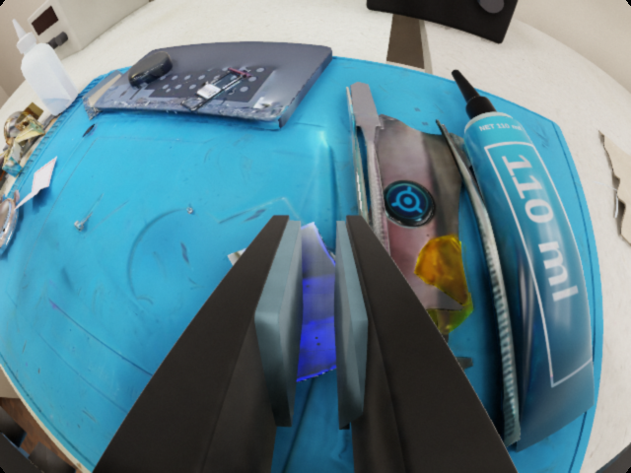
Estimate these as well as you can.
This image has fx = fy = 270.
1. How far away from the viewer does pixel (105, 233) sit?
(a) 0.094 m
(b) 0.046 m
a
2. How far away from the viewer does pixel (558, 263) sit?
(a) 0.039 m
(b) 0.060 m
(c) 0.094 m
b
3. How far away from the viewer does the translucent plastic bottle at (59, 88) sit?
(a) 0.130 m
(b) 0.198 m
a
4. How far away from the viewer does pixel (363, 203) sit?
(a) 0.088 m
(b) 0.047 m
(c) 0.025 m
a
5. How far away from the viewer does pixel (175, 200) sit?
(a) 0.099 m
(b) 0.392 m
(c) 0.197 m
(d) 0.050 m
a
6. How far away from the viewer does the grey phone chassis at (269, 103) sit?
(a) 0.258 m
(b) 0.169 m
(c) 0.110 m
c
